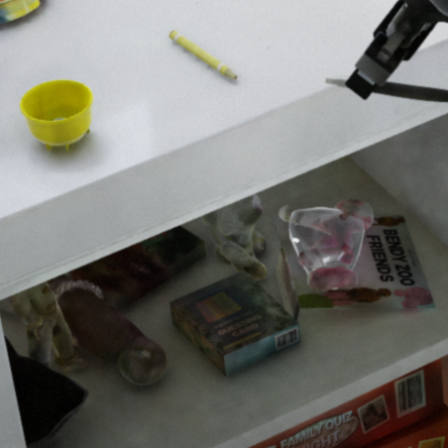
Operator: what depth is the yellow bowl at
No need to be exact.
Robot: 2.0 m
Operator: Estimate the true distance between the dark pen at x=403, y=91 and the toy at x=351, y=273. No need to be exact.
Robot: 0.5 m
Operator: Determine whether the yellow bowl is narrower than 0.03 m.
Robot: no
